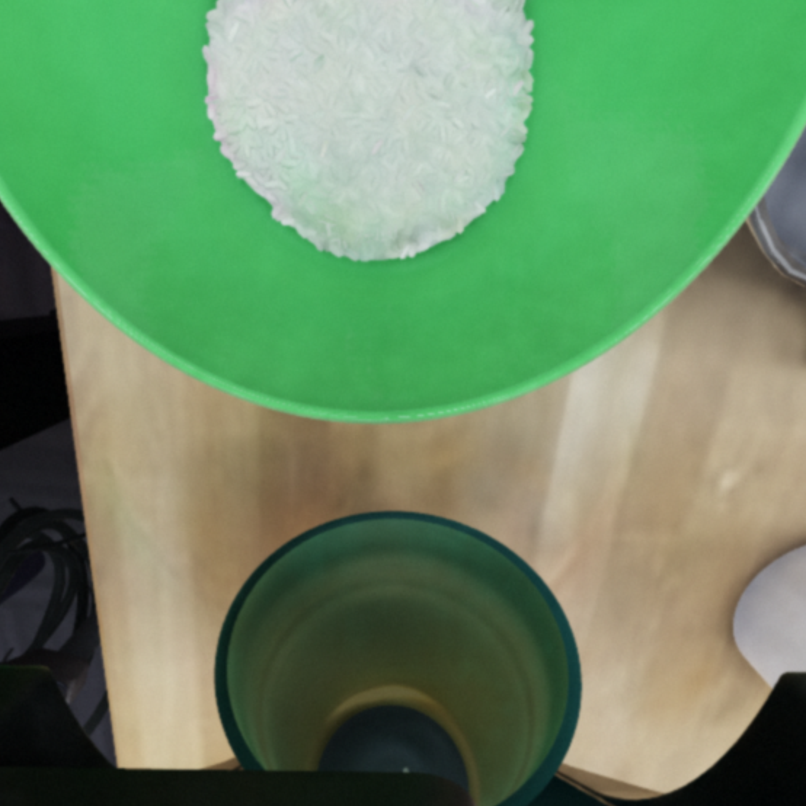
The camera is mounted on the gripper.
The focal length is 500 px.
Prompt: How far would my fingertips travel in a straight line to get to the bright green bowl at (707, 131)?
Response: 169 mm.

